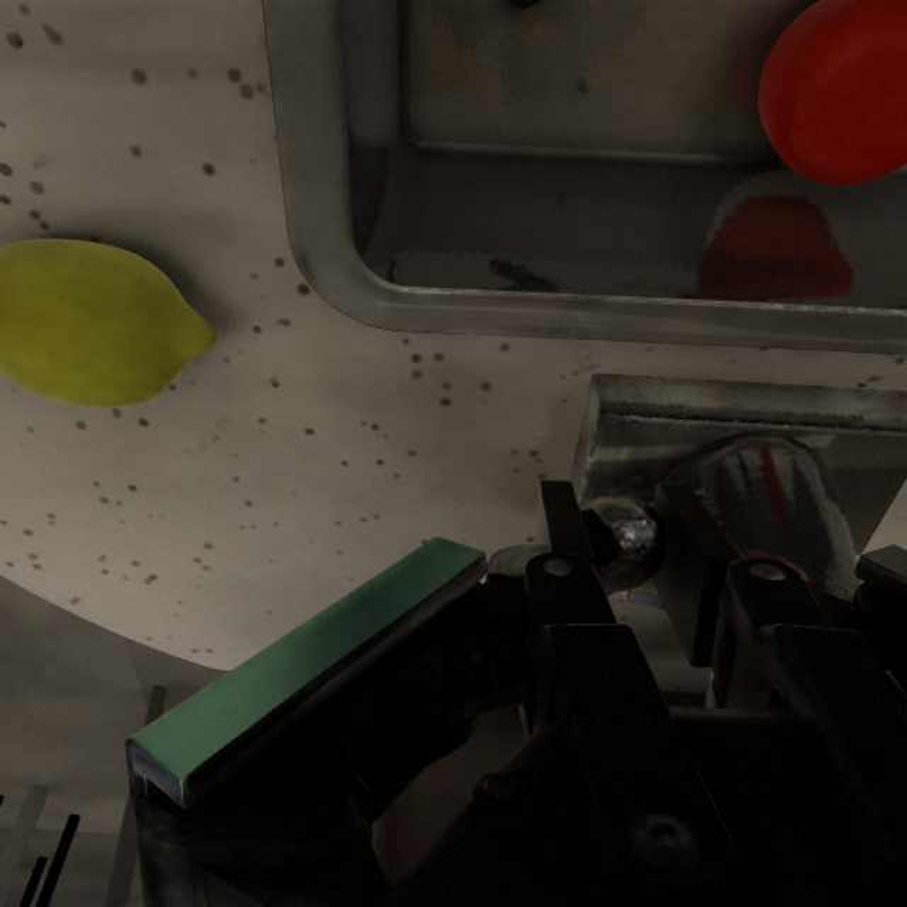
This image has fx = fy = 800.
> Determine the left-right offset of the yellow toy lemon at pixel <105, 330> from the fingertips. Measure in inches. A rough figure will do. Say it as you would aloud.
Left by four inches
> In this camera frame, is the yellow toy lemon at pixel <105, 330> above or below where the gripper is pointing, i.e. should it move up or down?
Up
